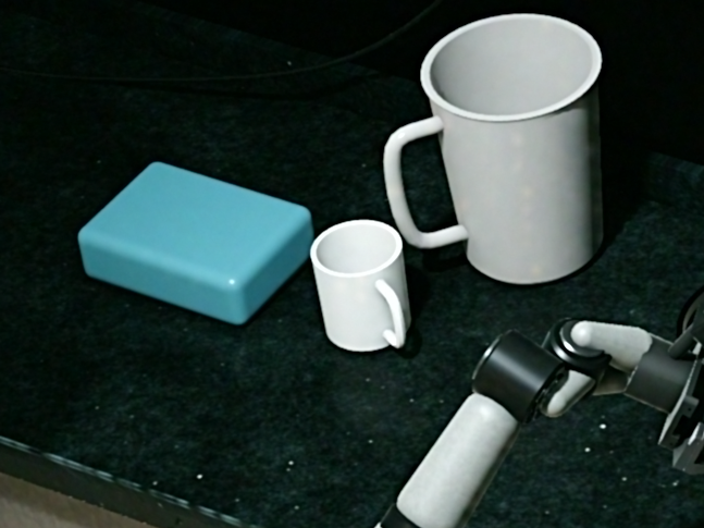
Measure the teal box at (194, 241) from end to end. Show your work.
Actual size ~ 20.8 cm
Endpoints: (101, 211), (294, 274)
Apparent size = sqrt((294 - 101)**2 + (274 - 211)**2) = 203 px
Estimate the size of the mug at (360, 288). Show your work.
Actual size ~ 12.9 cm
Endpoints: (352, 221), (369, 351)
Apparent size = sqrt((369 - 352)**2 + (351 - 221)**2) = 131 px
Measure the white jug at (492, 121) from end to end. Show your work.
Actual size ~ 25.7 cm
Endpoints: (492, 17), (494, 278)
Apparent size = sqrt((494 - 492)**2 + (278 - 17)**2) = 261 px
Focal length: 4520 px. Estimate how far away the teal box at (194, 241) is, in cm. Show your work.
Distance = focal length * actual size / apparent size = 4520 * 20.8 / 203 = 463.1 cm
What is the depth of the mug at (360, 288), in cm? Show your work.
Distance = focal length * actual size / apparent size = 4520 * 12.9 / 131 = 445.1 cm
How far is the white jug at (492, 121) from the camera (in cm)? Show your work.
Distance = focal length * actual size / apparent size = 4520 * 25.7 / 261 = 445.1 cm
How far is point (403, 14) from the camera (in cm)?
462.5
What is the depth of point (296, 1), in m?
4.699
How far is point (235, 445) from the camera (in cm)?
432.9
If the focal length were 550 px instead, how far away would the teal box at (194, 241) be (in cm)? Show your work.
Distance = focal length * actual size / apparent size = 550 * 20.8 / 203 = 56.4 cm
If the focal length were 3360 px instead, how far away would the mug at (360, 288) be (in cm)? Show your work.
Distance = focal length * actual size / apparent size = 3360 * 12.9 / 131 = 330.9 cm
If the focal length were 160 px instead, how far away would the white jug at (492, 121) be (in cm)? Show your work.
Distance = focal length * actual size / apparent size = 160 * 25.7 / 261 = 15.8 cm
